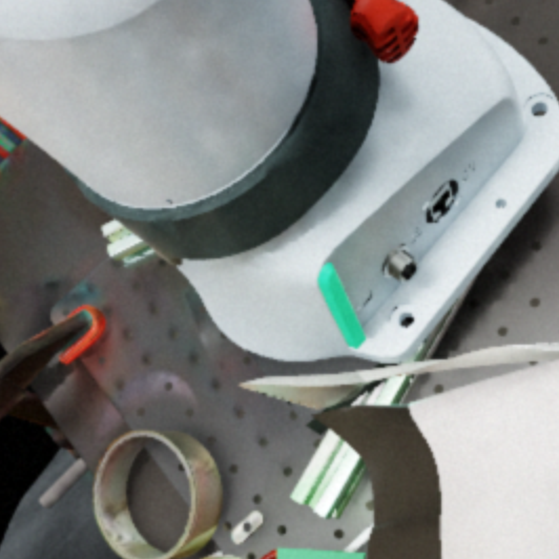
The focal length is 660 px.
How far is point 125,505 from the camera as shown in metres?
0.433

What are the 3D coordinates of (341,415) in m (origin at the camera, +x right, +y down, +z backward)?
(0.024, 0.052, -0.246)

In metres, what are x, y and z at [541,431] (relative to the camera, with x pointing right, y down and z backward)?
(0.070, 0.040, -0.167)

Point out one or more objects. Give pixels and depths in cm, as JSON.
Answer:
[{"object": "white curved shell", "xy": [547, 530], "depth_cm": 14.7}]

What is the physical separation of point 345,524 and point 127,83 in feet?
0.863

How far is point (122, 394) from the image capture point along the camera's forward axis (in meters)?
0.460

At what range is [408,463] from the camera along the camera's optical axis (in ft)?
0.645

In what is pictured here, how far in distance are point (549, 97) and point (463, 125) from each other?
0.290 ft

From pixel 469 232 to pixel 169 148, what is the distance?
0.597 feet

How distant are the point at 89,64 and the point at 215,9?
3.8 cm

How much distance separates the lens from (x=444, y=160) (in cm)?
31.5

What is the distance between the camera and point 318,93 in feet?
0.841

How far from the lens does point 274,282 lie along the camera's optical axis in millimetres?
303

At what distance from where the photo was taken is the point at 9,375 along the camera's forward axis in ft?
1.521

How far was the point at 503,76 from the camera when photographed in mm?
324
